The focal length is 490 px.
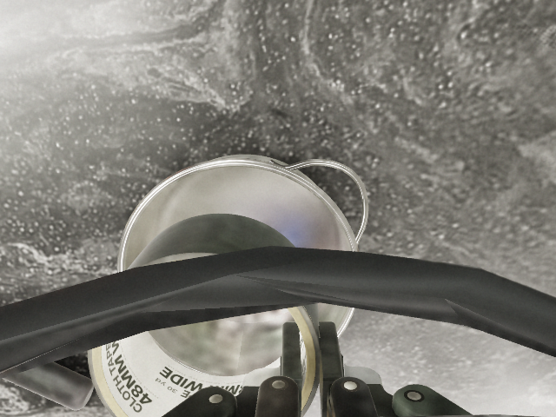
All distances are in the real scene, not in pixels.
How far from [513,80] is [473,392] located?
204mm

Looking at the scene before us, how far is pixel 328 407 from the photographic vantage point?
149 mm

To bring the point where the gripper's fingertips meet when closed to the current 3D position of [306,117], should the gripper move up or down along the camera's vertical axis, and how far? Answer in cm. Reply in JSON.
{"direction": "up", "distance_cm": 10.6}

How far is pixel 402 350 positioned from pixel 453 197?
0.107 metres

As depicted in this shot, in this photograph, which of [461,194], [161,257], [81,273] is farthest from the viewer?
[81,273]

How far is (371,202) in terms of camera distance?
11.43 inches

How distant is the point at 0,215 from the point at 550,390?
1.216 ft

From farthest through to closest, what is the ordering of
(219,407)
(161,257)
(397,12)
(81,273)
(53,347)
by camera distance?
1. (81,273)
2. (397,12)
3. (161,257)
4. (219,407)
5. (53,347)

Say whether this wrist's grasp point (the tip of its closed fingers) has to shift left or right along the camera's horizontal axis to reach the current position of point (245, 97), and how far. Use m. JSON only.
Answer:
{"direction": "left", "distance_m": 0.031}

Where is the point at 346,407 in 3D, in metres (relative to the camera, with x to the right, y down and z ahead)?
(0.019, 0.056, 0.137)

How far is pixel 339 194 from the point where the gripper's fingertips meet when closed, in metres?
0.117

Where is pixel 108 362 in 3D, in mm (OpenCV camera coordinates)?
(-65, 59, 188)

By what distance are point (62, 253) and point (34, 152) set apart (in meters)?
0.063

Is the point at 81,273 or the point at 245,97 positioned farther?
the point at 81,273

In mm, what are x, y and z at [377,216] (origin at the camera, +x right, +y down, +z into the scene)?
(60, 5, 293)

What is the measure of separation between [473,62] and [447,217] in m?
0.090

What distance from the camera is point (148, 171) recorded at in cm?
28.8

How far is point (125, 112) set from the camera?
27.9cm

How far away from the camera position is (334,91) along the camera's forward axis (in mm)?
272

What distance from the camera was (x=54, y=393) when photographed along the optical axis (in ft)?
0.981

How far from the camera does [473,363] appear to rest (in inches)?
12.58

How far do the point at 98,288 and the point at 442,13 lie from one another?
0.269m

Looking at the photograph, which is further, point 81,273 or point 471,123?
point 81,273

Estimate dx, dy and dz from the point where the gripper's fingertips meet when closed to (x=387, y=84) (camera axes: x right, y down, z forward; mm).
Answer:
(49, -124, 77)

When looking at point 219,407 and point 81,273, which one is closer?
point 219,407

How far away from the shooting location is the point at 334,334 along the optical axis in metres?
0.179

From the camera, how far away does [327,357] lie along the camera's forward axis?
165mm
